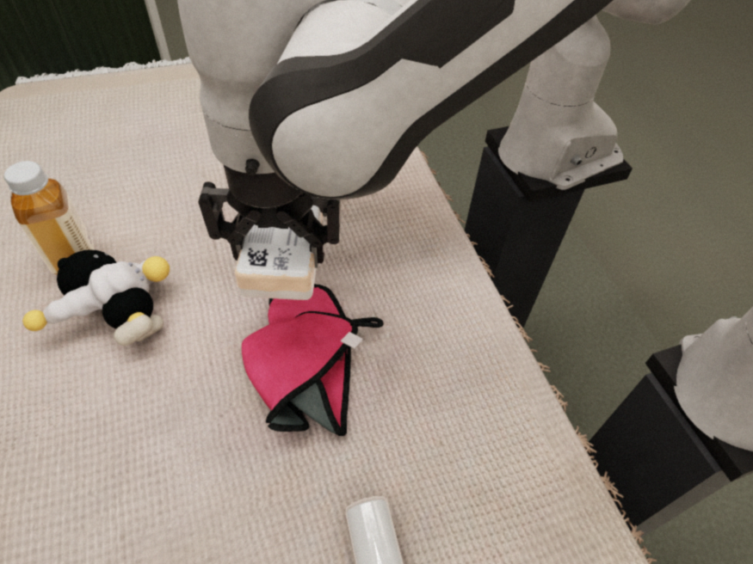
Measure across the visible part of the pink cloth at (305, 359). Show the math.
Actual size ≈ 13.8 cm
Opposite edges: (244, 339), (350, 375)
Size in the image = √((350 − 244)² + (375 − 339)²) = 112 px
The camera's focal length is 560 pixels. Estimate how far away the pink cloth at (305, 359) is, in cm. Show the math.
Distance from the camera = focal length × actual size ÷ size in the image = 560 × 13.8 ÷ 112 = 69.0 cm
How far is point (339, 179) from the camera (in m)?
0.344
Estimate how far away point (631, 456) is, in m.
0.833
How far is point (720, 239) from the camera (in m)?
1.913
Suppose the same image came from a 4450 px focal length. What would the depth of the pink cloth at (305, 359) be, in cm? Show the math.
Distance from the camera = focal length × actual size ÷ size in the image = 4450 × 13.8 ÷ 112 = 548.3 cm
